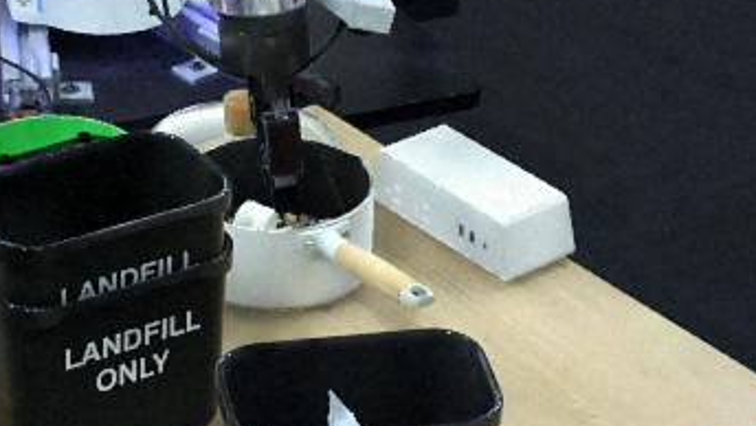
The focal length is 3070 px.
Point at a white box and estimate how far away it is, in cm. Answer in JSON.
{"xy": [502, 218], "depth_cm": 255.0}
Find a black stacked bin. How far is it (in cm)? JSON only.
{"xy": [80, 354], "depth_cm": 222.9}
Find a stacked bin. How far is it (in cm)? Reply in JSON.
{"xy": [45, 220], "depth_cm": 230.8}
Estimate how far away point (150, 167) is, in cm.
233.9
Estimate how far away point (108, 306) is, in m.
2.224
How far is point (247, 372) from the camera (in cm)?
216.2
